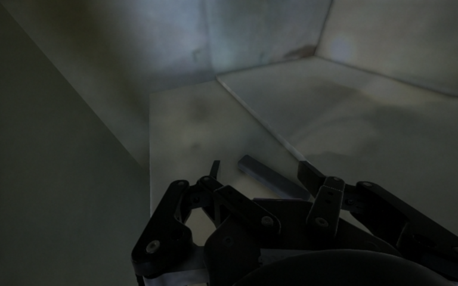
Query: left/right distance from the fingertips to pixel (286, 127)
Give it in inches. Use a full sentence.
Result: The left/right gap between the gripper fingers and pixel (286, 127) measures 2.5in right.
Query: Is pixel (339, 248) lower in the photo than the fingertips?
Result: Yes.
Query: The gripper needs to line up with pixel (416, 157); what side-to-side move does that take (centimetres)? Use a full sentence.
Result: Centering the tool tip on pixel (416, 157) calls for a sideways translation of 21.9cm right.
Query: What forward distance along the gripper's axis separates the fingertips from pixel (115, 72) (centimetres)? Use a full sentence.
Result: The approach depth from the fingertips to pixel (115, 72) is about 20.5cm.
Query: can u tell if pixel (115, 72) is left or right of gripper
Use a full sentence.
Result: With the gripper as reference, pixel (115, 72) sits to the left.
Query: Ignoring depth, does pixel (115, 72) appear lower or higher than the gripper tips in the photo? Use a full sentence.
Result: Pixel (115, 72) is higher in the photo.
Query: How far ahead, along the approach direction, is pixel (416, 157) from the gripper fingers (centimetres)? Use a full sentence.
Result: In the pointing direction, the distance still to close between the jaws and pixel (416, 157) is 3.1cm.
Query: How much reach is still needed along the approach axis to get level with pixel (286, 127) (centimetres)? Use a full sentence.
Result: Projected onto the approach axis, the distance from the fingertips to pixel (286, 127) comes to 9.0cm.
